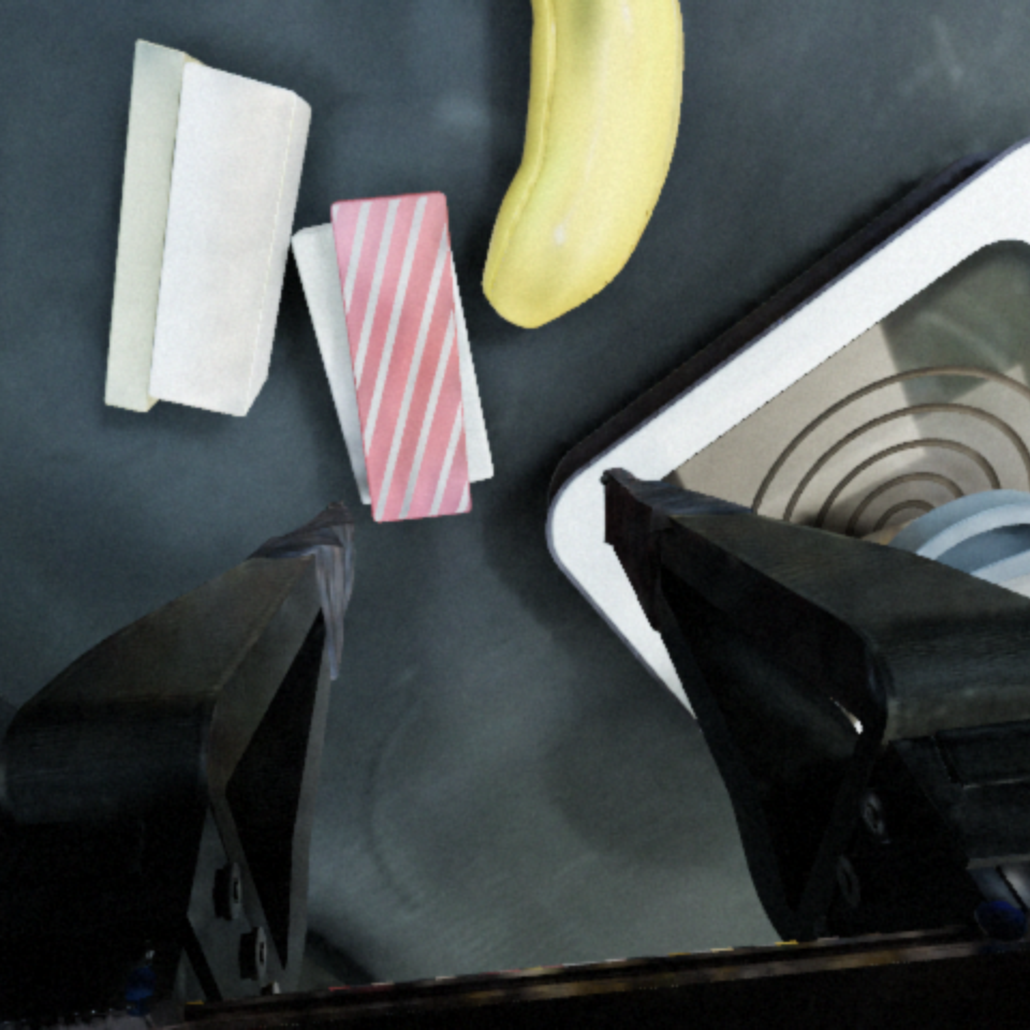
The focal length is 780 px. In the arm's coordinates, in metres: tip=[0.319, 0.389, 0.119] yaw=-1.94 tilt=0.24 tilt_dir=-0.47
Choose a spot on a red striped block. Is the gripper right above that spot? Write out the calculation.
Red striped block: pixel (425, 385)
Where the gripper would land: (458, 433)
Gap right in the picture ≈ -0.007 m
Gap up in the picture ≈ 0.012 m
Picture right, in the arm's axes = (cos(yaw), sin(yaw)) = (cos(-1.94), sin(-1.94)) = (-0.361, -0.933)
Picture up, in the arm's axes = (-sin(yaw), cos(yaw)) = (0.933, -0.361)
Move = gap right × picture right + gap up × picture up = -0.007 × (-0.361, -0.933) + 0.012 × (0.933, -0.361) = (0.014, 0.002) m
Target = tip + move = (0.319, 0.389) + (0.014, 0.002) = (0.333, 0.391) m
Distance to move = √(0.014² + 0.002²) = 0.014 m
Lined up (within 0.02 m)? 0.014 < 0.02, so yes
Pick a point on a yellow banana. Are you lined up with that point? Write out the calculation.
Yellow banana: pixel (565, 239)
Where the gripper would land: (458, 433)
Gap right in the picture ≈ 0.027 m
Gap up in the picture ≈ 0.041 m
Picture right, in the arm's axes = (cos(yaw), sin(yaw)) = (cos(-1.94), sin(-1.94)) = (-0.361, -0.933)
Picture up, in the arm's axes = (-sin(yaw), cos(yaw)) = (0.933, -0.361)
Move = gap right × picture right + gap up × picture up = 0.027 × (-0.361, -0.933) + 0.041 × (0.933, -0.361) = (0.029, -0.040) m
Target = tip + move = (0.319, 0.389) + (0.029, -0.040) = (0.348, 0.349) m
Distance to move = √(0.029² + (-0.040)²) = 0.049 m
Lined up (within 0.02 m)? 0.049 ≥ 0.02, so no
